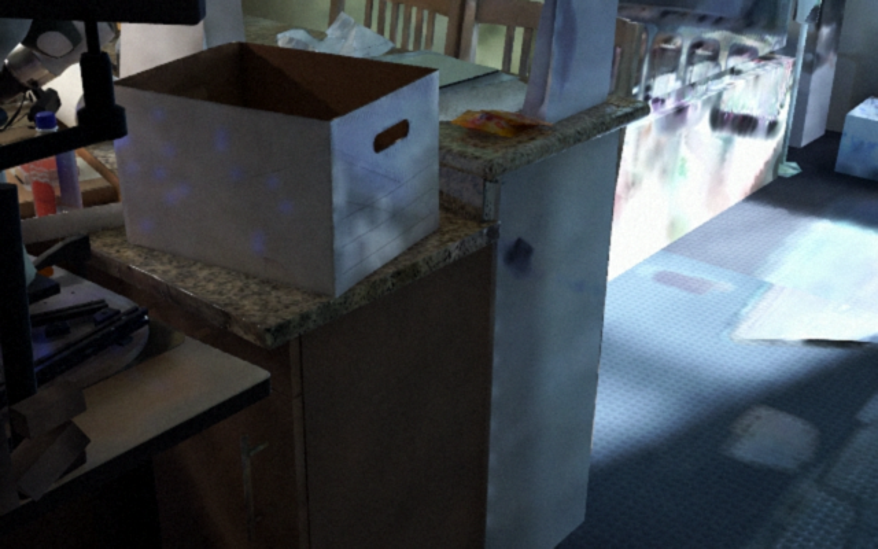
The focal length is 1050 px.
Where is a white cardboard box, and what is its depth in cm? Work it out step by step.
Location: (369, 180)
Opposite edges: (113, 147), (438, 189)
Apparent size = sqrt((438 - 113)^2 + (189 - 147)^2) = 328 px
Real size ≈ 49.5 cm
Depth = focal length * real size / apparent size = 1050 * 49.5 / 328 = 158.5 cm
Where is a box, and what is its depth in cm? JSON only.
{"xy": [284, 276], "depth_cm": 150.2}
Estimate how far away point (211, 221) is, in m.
1.526
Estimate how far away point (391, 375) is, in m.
1.652
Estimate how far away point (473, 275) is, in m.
1.755
